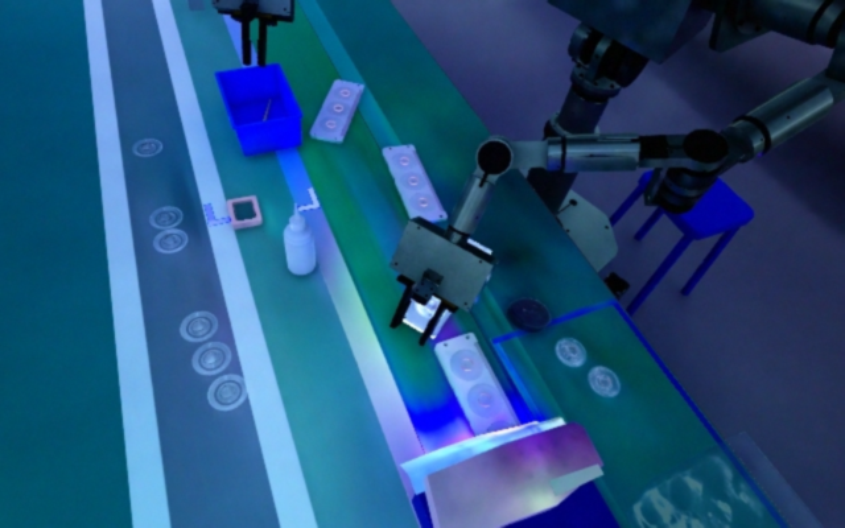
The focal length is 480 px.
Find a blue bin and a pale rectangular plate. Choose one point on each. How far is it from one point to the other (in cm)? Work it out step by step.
Blue bin: at (246, 82), depth ≈ 106.2 cm
Pale rectangular plate: at (330, 124), depth ≈ 108.8 cm
Difference in the image plane ≈ 20.0 cm
Depth difference = 108.8 - 106.2 = 2.6 cm
Straight-line distance = √(difference in the image plane² + depth difference²) = √(20.0² + 2.6²) = 20.2 cm
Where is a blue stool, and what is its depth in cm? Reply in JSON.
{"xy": [714, 210], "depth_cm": 156.0}
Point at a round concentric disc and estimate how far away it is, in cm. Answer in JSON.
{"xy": [217, 383], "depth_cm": 70.6}
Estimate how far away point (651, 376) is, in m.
0.815
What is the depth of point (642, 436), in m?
0.749
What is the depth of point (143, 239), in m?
0.840
